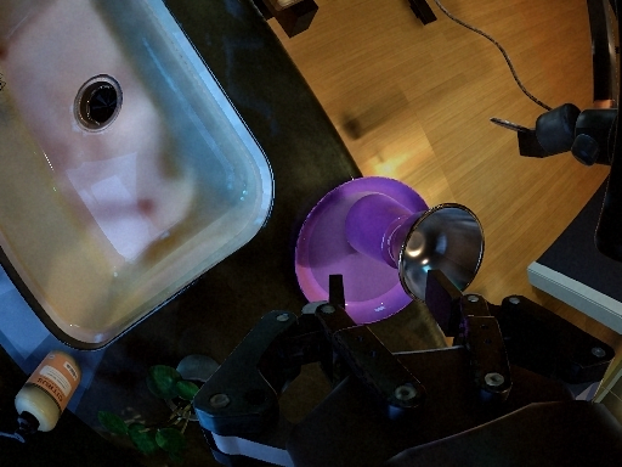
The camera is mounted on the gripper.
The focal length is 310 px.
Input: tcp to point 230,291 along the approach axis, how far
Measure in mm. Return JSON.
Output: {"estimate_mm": 177}
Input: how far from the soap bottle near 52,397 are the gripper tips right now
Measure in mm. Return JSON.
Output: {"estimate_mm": 424}
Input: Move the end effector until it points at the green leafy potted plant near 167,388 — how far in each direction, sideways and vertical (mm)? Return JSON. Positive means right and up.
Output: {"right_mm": -205, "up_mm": -169}
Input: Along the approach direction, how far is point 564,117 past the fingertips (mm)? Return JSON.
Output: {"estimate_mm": 8}
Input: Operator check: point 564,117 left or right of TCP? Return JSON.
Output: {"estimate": "right"}
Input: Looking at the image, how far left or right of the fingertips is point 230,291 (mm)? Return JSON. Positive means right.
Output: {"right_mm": -147}
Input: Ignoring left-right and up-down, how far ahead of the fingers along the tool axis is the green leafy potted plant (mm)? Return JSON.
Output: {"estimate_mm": 73}
